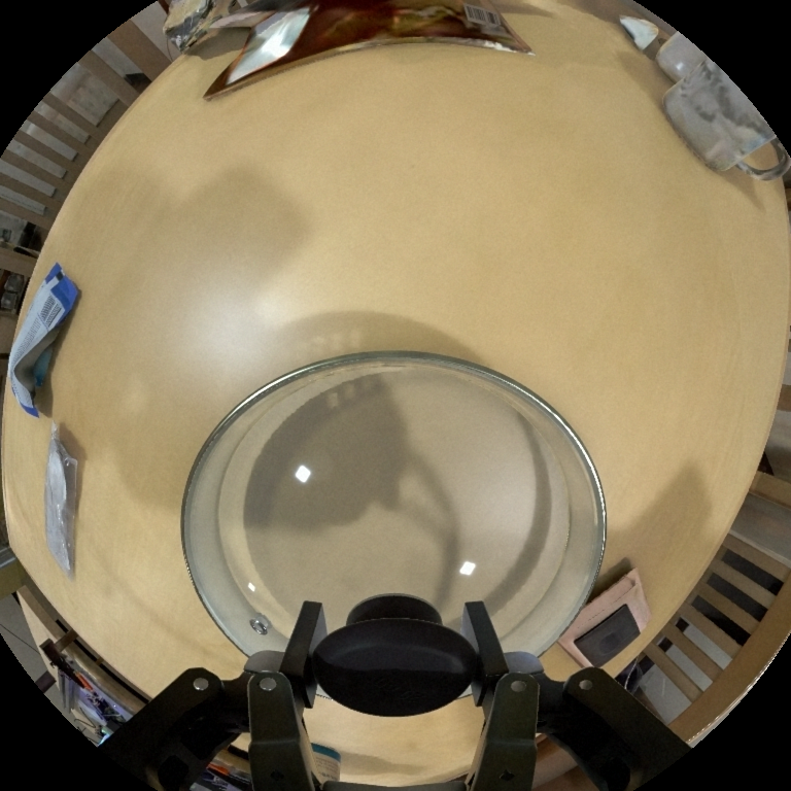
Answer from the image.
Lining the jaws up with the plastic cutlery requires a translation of two hundred seventy-eight millimetres left and four millimetres up.
